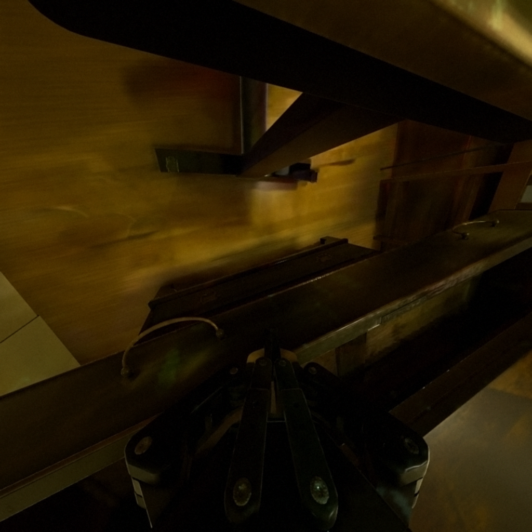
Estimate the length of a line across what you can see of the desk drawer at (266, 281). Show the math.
Actual size ~ 96.2 cm
Edge pixels: (149, 320), (366, 248)
Apparent size = sqrt((366 - 149)**2 + (320 - 248)**2) = 229 px
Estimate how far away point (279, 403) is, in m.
0.09
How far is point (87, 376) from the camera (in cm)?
17.1
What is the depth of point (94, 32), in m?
0.10
